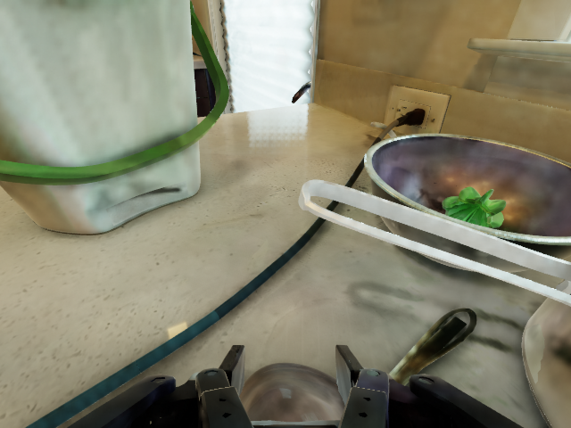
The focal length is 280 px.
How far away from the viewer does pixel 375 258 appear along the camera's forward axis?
267 millimetres

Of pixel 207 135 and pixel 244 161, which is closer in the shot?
pixel 244 161

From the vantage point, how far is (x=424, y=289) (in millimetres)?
236

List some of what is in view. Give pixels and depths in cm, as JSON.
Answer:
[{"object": "dark cord", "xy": [86, 399], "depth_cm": 15.1}]

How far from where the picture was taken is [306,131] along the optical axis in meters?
0.565

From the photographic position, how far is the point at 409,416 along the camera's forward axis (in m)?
0.102

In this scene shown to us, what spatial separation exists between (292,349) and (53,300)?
0.645ft

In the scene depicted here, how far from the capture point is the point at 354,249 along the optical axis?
0.909ft

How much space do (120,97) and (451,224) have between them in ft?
0.930

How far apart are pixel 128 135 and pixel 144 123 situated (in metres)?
0.019

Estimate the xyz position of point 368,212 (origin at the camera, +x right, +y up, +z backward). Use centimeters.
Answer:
(9.8, 0.2, -32.9)

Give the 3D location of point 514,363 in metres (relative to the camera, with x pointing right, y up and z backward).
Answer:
(0.153, -0.100, -0.186)

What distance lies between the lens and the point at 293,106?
725mm

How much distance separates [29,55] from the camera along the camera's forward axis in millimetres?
196

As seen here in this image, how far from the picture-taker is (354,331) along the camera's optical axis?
0.670 feet

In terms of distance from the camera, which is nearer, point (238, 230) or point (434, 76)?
point (238, 230)

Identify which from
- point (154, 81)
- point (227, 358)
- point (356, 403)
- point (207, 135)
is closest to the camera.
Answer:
point (356, 403)

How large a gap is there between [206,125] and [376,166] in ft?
0.646
